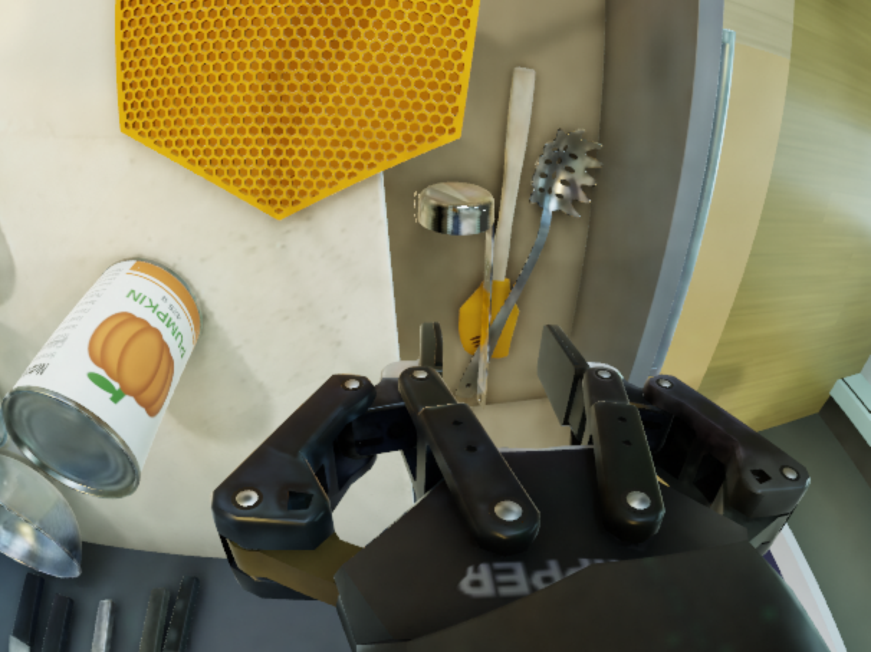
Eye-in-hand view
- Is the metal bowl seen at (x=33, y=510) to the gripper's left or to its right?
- Horizontally, the metal bowl seen at (x=33, y=510) is offset from the gripper to the left.
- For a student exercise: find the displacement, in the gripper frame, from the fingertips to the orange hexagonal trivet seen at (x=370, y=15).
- To touch the orange hexagonal trivet seen at (x=370, y=15), the robot must shift its gripper 0.048 m left, 0.134 m up and 0.049 m forward.
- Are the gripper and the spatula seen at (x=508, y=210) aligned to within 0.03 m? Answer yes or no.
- no
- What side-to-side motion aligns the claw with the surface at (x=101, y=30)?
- The lateral move that lines the hand up with the surface at (x=101, y=30) is 0.182 m left.
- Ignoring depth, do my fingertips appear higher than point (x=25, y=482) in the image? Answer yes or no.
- Yes.
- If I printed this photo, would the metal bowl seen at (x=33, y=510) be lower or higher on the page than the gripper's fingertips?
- The metal bowl seen at (x=33, y=510) is lower in the photo.
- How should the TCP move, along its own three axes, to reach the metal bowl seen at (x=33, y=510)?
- The fingertips will meet the metal bowl seen at (x=33, y=510) after a gripper-frame move of 0.388 m left, 0.204 m down and 0.044 m forward.
